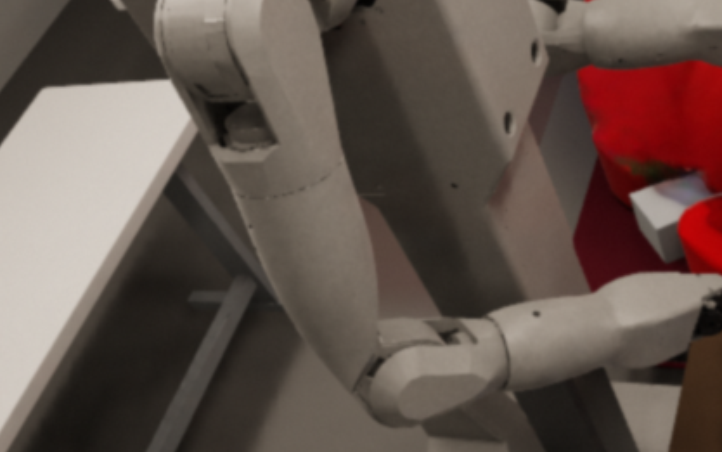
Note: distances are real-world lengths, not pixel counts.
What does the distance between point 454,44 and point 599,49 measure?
431 mm

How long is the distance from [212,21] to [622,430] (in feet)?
3.889

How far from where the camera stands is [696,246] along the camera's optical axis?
191.3cm

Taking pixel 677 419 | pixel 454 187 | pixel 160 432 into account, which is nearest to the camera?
pixel 454 187

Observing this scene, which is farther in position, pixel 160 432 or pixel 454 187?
pixel 160 432

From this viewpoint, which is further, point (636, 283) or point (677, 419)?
point (677, 419)

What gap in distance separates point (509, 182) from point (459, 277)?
156 mm

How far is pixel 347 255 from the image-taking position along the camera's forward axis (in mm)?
1048

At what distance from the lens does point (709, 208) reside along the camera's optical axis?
194.5 cm

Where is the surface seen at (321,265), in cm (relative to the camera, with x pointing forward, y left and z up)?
(104.0, 3.7, -4.1)

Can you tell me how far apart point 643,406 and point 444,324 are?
979 mm

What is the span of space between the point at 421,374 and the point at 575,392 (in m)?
0.551

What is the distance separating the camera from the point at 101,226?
233.0cm

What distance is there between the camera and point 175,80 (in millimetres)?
980

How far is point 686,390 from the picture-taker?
1713 mm

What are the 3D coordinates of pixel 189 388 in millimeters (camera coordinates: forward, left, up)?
(2742, 435, -426)

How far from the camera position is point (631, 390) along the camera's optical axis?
2.072 m

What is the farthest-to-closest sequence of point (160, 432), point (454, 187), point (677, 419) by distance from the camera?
point (160, 432) → point (677, 419) → point (454, 187)

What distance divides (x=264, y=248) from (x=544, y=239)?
51.2cm

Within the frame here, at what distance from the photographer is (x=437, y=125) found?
1.173 m

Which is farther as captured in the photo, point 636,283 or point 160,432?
point 160,432

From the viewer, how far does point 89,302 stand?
2209mm

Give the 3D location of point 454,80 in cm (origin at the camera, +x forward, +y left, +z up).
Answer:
(110.9, -10.2, 15.3)
